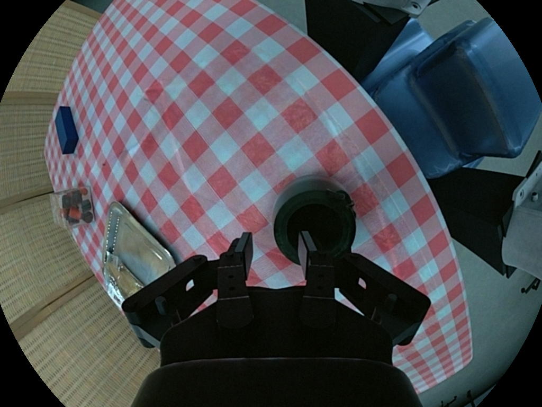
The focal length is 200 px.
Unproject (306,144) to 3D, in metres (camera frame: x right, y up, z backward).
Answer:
(0.040, 0.065, -0.211)

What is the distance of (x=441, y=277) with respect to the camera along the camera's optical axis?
0.209m

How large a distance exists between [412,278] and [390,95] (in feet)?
1.167

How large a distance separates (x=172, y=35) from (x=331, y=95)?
26.3cm

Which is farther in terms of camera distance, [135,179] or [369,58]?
[369,58]

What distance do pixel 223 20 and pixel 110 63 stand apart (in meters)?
0.262

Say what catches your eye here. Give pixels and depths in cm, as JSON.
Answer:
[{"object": "clear package", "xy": [66, 209], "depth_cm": 24.9}, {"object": "dark blue box", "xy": [68, 141], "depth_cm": 26.5}]

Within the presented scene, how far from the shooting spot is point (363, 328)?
0.055 m

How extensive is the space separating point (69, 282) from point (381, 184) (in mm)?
1010

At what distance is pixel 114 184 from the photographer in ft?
0.932

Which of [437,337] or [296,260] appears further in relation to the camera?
[437,337]

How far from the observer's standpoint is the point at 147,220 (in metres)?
0.281

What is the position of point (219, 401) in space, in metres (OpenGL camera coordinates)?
(-0.007, -0.027, -0.017)

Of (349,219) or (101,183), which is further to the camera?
(101,183)

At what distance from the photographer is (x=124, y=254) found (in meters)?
0.316

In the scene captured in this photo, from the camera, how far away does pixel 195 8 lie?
18.8 centimetres

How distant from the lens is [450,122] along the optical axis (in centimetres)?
24.5

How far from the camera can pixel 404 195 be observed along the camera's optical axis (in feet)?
0.657
